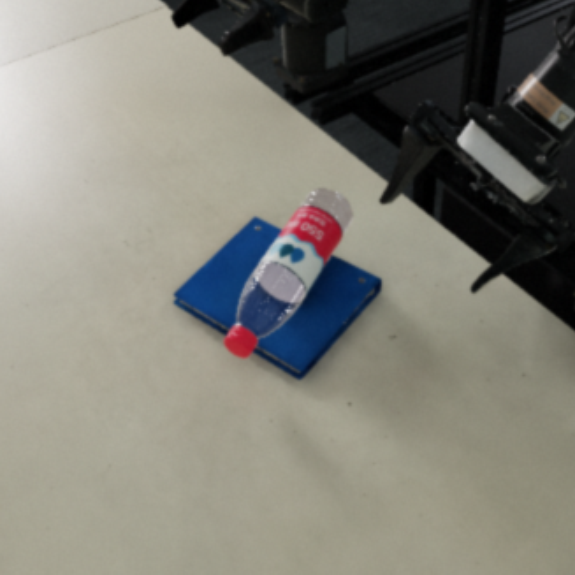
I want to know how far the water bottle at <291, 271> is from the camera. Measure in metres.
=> Approx. 0.857m
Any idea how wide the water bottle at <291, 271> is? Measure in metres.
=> Approx. 0.061m
